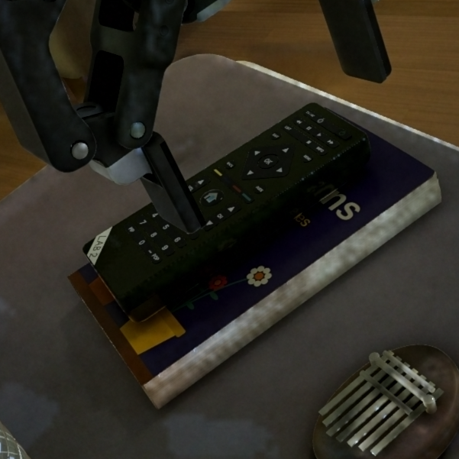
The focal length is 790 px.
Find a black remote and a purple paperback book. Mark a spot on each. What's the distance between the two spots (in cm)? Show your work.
Black remote: pixel (301, 163), depth: about 42.6 cm
Purple paperback book: pixel (332, 221), depth: about 41.9 cm
Gap across the image: about 3.5 cm
Depth gap = 42.6 - 41.9 = 0.7 cm
Total distance = sqrt(gap across the image^2 + depth gap^2) = sqrt(3.5^2 + 0.7^2) = 3.6 cm
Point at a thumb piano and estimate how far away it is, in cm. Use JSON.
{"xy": [425, 385], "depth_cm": 33.5}
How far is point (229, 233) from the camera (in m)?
0.41
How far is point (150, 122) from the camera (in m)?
0.23
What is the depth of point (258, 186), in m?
0.42
